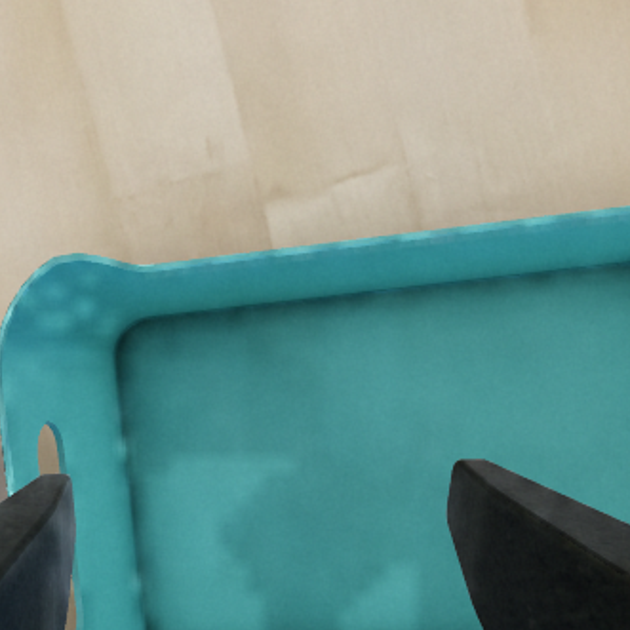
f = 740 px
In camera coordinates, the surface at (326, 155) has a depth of 250 mm.
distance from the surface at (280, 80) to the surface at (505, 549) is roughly 191 mm
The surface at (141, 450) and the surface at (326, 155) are 114 mm apart.
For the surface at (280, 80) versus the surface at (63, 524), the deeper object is the surface at (280, 80).
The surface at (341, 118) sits 251 mm from the camera.
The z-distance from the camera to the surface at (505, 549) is 94 mm.
